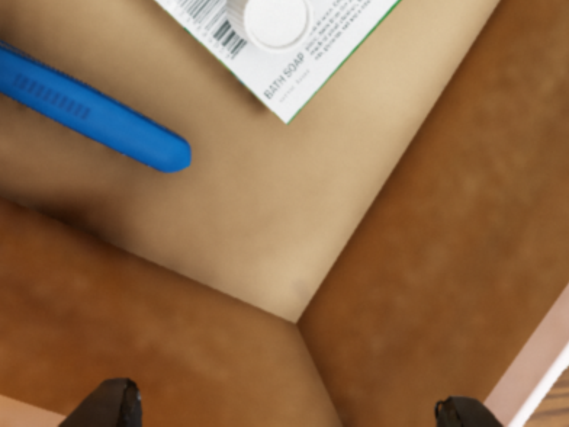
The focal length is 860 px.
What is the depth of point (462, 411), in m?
0.09
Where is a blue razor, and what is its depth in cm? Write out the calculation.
Pixel: (90, 122)
Endpoints: (44, 114), (65, 72)
Span in the image = sqrt((65 - 44)^2 + (114 - 72)^2) = 47 px
Actual span ≈ 1.2 cm
Distance from the camera = focal length * actual span / span in the image = 860 * 1.2 / 47 = 22.0 cm
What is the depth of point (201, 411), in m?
0.19
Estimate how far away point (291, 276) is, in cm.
26.2
